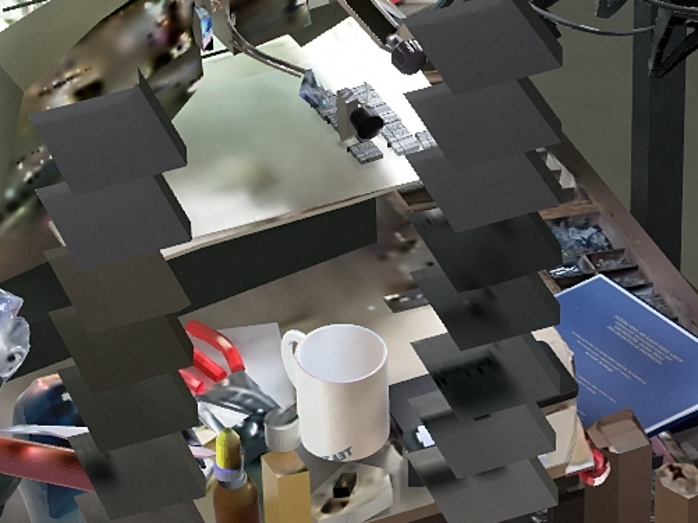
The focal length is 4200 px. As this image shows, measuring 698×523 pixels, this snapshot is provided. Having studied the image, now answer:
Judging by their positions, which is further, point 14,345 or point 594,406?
point 594,406

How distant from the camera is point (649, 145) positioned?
4480 millimetres

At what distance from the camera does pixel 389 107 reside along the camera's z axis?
12.910 ft

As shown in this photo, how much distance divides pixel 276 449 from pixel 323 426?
100 millimetres

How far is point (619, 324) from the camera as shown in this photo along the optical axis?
4199 millimetres

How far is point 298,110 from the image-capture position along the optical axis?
12.947 ft

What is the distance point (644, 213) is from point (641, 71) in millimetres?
183

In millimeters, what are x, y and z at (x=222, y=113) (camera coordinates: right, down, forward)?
(-119, -139, 3946)

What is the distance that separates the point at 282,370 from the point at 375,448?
0.144 m

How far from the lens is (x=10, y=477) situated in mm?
3636

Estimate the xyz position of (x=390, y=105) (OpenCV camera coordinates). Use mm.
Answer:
(39, -147, 3949)

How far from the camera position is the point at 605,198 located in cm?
439.7

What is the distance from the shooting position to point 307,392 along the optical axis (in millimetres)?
3681

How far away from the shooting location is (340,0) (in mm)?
3846

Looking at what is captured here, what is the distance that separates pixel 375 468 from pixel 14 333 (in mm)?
337

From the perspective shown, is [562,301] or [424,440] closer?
[424,440]

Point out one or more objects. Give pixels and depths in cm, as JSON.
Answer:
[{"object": "white mug", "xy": [339, 417], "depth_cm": 368.2}, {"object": "square bottle", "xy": [296, 497], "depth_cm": 361.0}]
